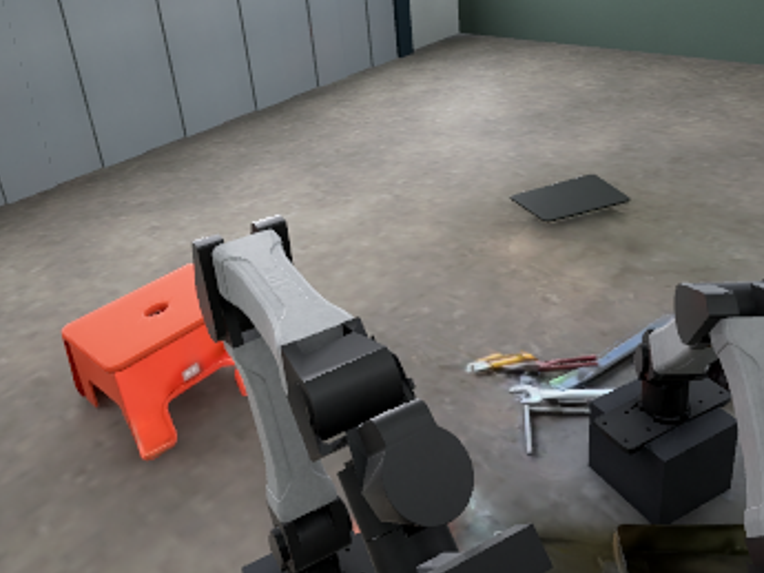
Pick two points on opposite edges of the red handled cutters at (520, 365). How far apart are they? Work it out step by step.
Physical size: about 18.5 cm
Edges: (474, 364), (577, 367)
Size in the image = sqrt((577 - 474)^2 + (367 - 364)^2) = 103 px
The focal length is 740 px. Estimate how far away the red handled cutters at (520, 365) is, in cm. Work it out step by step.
Depth = focal length * physical size / size in the image = 740 * 18.5 / 103 = 132.9 cm
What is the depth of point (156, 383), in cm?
125.1
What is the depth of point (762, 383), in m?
0.64
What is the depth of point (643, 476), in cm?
102.5
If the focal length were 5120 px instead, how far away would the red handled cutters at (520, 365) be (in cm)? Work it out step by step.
Depth = focal length * physical size / size in the image = 5120 * 18.5 / 103 = 919.6 cm
